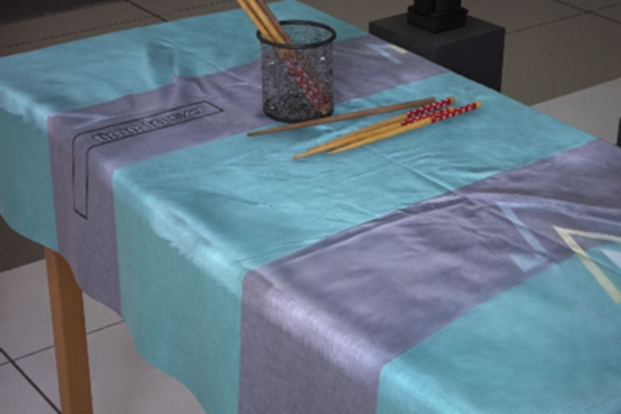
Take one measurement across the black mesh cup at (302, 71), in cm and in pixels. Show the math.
Physical size: about 8.2 cm
Opposite edges: (261, 71), (332, 71)
Size in pixels = 332 - 261 = 71 px
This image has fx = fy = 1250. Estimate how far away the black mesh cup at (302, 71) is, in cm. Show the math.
Distance from the camera = focal length * physical size / size in pixels = 1250 * 8.2 / 71 = 144.4 cm
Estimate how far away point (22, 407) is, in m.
2.182
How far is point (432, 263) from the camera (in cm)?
117.4
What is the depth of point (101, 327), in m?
2.416
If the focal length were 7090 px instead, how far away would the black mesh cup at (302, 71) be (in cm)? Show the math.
Distance from the camera = focal length * physical size / size in pixels = 7090 * 8.2 / 71 = 818.8 cm
